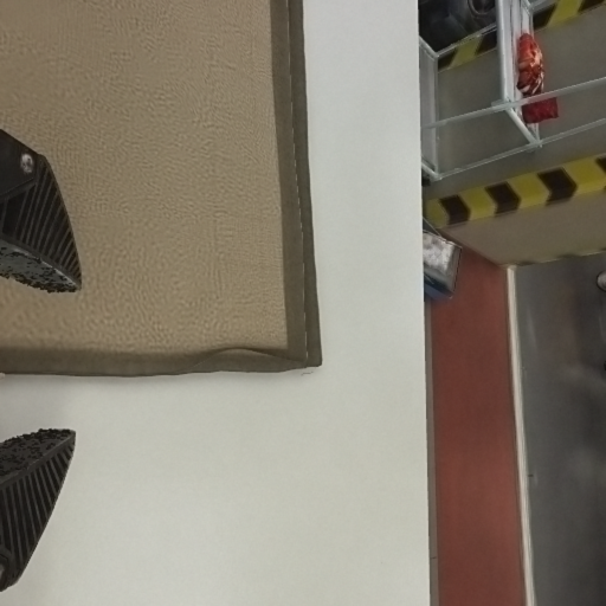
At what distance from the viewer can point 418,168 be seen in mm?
526

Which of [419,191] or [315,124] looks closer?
[315,124]

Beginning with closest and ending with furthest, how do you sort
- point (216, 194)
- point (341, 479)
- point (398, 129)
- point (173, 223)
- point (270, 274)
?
point (173, 223)
point (216, 194)
point (270, 274)
point (341, 479)
point (398, 129)

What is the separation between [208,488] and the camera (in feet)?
0.99

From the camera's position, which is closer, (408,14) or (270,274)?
(270,274)

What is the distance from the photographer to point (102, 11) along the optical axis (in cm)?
28.3

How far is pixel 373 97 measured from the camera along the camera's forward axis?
0.48 meters

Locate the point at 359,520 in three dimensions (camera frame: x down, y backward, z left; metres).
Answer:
(0.144, -0.394, -0.037)

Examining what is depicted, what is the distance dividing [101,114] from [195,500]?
190mm

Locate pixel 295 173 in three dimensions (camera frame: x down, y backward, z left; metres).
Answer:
(-0.083, -0.381, 0.005)

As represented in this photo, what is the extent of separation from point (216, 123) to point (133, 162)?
65 mm

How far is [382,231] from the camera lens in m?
0.47

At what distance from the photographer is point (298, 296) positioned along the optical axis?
1.192 feet

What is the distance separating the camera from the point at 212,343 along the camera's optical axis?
0.31m

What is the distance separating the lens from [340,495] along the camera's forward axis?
1.252 ft

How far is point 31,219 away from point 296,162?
0.836ft

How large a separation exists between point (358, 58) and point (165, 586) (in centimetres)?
39.4
